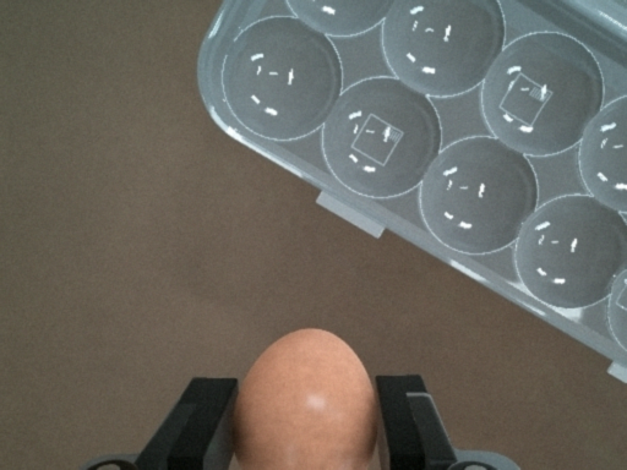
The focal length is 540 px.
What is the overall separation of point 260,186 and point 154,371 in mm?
104

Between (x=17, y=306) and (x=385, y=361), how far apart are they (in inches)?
7.00

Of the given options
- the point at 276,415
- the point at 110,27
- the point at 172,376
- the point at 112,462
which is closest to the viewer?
the point at 112,462

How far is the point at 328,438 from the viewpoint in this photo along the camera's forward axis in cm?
13.1

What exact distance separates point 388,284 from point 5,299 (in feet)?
0.599

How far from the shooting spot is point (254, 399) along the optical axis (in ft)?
0.457

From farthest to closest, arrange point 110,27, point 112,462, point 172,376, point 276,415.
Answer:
point 172,376 → point 110,27 → point 276,415 → point 112,462

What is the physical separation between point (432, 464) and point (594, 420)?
0.634 ft

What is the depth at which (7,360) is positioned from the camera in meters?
0.261

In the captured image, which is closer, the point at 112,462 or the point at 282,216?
the point at 112,462

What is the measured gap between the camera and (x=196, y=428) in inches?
5.07

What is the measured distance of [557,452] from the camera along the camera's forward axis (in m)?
0.263

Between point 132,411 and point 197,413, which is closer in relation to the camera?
point 197,413

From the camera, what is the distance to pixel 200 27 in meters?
0.238

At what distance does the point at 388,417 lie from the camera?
131mm

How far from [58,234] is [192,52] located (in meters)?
0.105

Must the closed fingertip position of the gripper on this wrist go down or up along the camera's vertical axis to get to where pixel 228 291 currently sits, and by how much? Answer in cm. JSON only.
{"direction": "up", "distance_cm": 2.3}

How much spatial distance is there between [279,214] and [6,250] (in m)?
0.130

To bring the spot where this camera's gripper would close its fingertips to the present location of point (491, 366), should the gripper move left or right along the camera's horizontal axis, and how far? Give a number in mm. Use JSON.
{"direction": "right", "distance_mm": 87}

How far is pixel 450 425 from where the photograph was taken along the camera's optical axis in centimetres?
26.2

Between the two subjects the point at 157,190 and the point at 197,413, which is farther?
the point at 157,190

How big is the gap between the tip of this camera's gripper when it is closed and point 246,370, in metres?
0.103

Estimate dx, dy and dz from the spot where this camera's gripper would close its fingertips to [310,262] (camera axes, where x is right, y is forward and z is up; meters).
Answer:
(0.000, 0.089, 0.037)

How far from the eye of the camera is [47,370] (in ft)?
0.857

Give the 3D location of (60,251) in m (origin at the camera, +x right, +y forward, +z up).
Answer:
(-0.119, 0.253, -0.008)

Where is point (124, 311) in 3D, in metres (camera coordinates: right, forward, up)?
(-0.090, 0.256, -0.037)

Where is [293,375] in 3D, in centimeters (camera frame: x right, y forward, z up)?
(-0.5, 14.0, -3.6)
